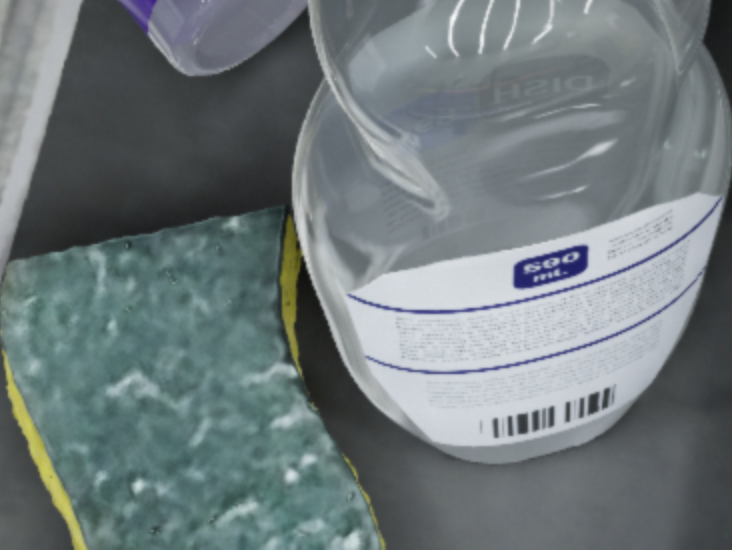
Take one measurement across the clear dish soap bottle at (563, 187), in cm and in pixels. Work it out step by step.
True size ≈ 8.2 cm
Edge pixels: (292, 187), (729, 187)
Apparent size = 729 − 292 = 437 px
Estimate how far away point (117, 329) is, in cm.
53.2
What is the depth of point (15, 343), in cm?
53.3
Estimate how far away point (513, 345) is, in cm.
46.4
